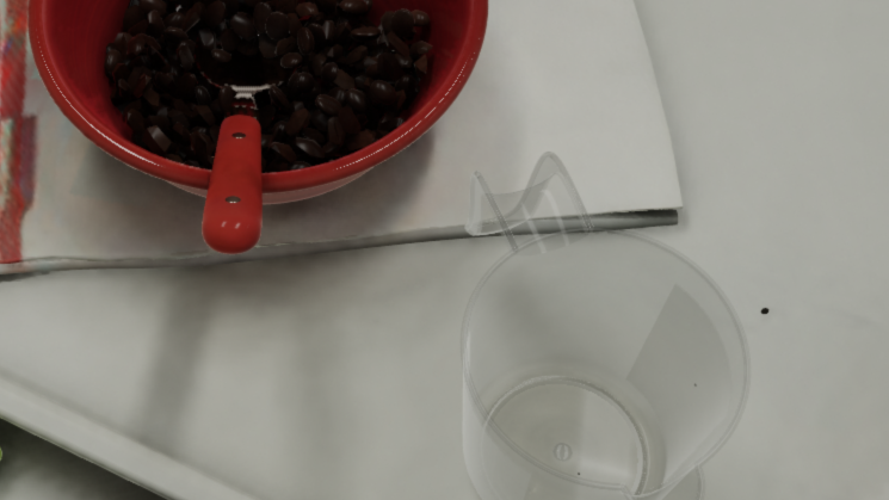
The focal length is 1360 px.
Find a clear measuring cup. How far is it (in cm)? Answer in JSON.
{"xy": [555, 333], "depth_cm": 46.0}
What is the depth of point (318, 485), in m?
0.460
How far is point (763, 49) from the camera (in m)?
0.543
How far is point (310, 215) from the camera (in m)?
0.506
